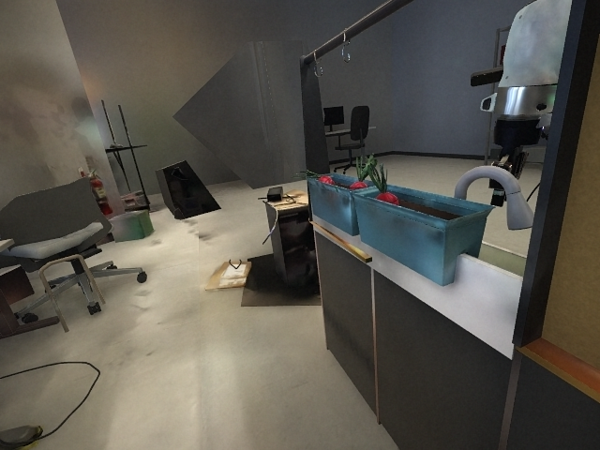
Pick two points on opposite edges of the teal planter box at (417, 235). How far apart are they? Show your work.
Physical span ≈ 24.3 cm
Edges: (358, 223), (479, 248)
Apparent span = √((479 − 358)² + (248 − 223)²) = 124 px
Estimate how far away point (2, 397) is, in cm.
114.0
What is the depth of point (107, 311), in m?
1.655
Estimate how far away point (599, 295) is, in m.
0.317
